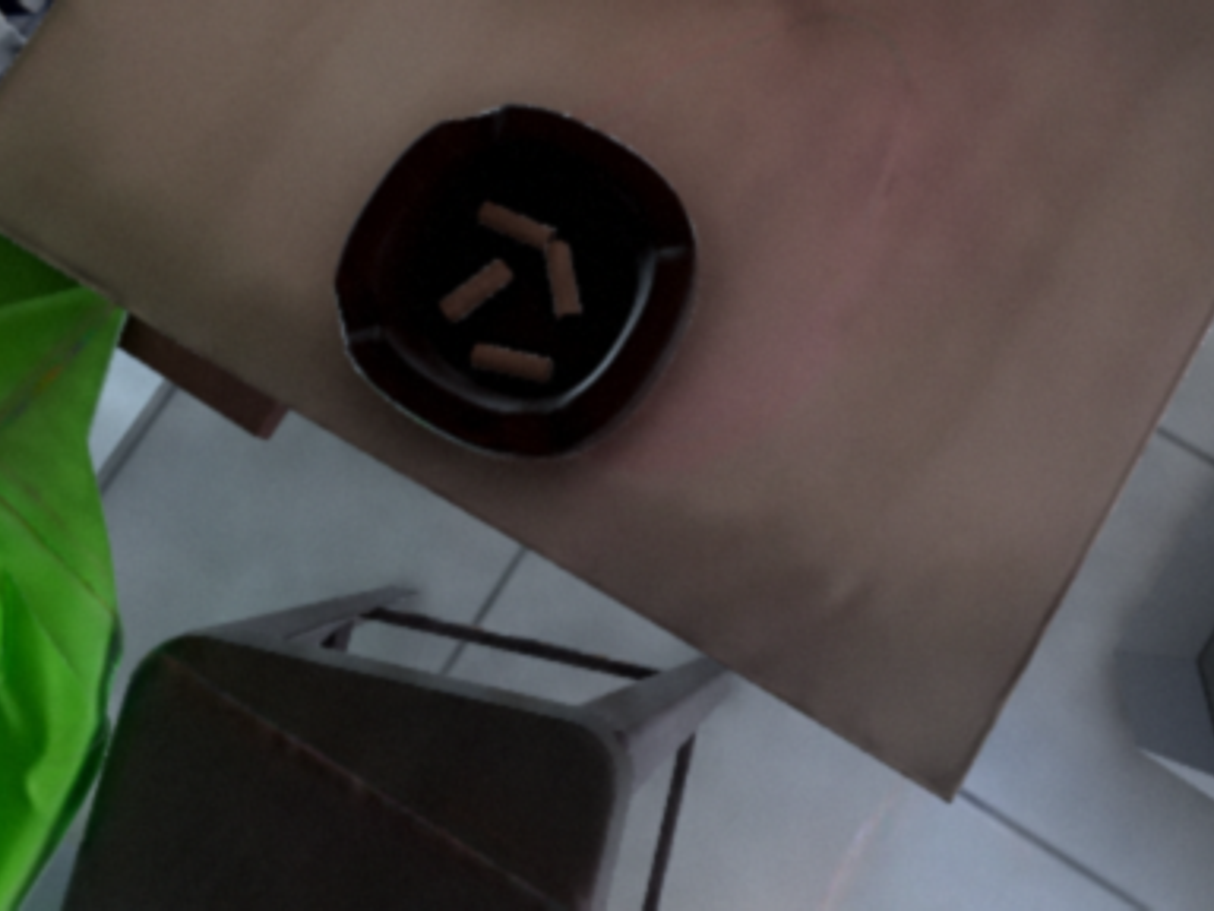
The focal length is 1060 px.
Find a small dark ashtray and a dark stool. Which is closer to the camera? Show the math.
Small dark ashtray: pixel (551, 150), depth ≈ 32.0 cm
Dark stool: pixel (289, 751), depth ≈ 60.5 cm
Compare the depths: 32.0 < 60.5
Closer to the camera: small dark ashtray
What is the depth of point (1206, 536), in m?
0.930
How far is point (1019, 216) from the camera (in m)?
0.340
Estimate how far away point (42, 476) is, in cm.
57.8
